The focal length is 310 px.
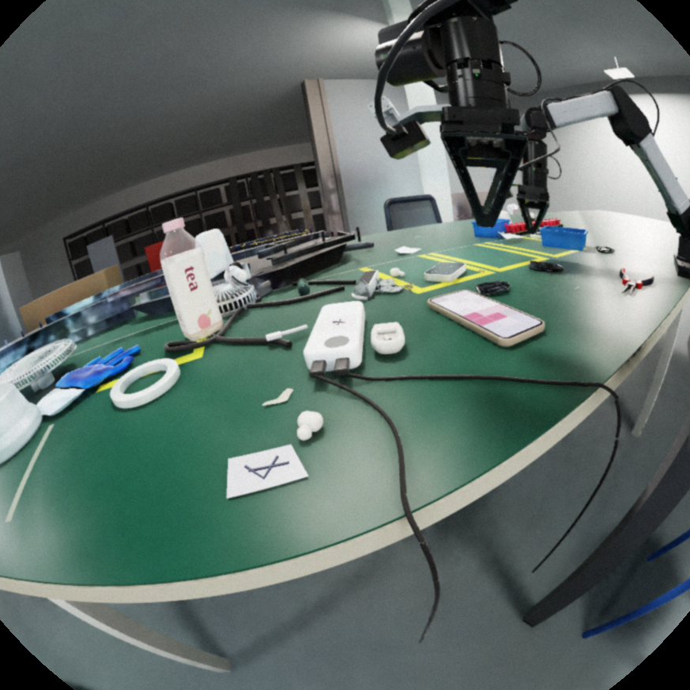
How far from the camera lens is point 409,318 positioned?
16.54 inches

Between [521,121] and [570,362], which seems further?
[521,121]

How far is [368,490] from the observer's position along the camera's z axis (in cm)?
18.5

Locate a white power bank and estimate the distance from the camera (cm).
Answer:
(325, 337), 34.1 cm

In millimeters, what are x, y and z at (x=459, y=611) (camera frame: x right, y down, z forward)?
(295, 691, 543)

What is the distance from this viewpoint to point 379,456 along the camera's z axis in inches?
8.26

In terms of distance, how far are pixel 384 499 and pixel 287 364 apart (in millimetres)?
216

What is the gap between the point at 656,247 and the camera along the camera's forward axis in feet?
2.056

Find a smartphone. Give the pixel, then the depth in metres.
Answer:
(466,305), 0.401 metres

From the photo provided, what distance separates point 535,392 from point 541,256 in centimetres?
56.3

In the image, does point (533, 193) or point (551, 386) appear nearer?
point (551, 386)

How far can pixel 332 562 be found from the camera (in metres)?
0.159

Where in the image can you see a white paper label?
(283, 460)

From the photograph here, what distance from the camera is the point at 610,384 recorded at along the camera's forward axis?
0.731 feet

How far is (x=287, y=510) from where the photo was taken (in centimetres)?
17.8

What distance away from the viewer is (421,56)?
19.3 centimetres

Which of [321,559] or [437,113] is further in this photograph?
[437,113]

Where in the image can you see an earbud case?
[391,334]

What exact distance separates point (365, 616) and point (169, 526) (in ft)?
2.431

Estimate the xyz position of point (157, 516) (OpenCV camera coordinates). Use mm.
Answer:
(-137, 128, 173)

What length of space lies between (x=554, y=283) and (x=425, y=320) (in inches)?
11.22
